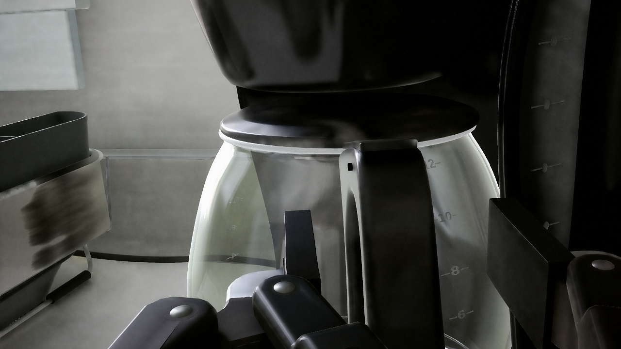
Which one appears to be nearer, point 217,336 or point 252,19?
point 217,336

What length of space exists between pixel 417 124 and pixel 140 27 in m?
0.445

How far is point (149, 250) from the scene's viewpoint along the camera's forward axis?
0.647 m

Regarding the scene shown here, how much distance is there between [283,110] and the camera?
0.902ft

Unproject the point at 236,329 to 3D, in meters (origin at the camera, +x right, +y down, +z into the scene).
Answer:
(-0.013, 0.028, 0.117)

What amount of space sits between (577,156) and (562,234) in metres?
0.030

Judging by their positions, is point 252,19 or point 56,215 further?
point 56,215

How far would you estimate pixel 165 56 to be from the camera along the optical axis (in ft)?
2.026

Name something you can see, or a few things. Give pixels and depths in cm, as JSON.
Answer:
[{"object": "dish rack", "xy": [40, 149], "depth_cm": 47.9}]

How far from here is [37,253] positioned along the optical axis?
1.542ft

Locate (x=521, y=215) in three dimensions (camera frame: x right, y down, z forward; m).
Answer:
(0.050, 0.010, 0.153)

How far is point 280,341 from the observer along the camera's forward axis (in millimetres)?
105

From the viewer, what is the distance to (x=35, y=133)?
47.0 cm

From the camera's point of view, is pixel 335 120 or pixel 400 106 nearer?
pixel 335 120

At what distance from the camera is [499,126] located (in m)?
0.223

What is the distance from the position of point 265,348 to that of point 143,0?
55.1 cm

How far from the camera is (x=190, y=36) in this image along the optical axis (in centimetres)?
60.5

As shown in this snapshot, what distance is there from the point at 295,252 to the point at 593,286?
0.193ft
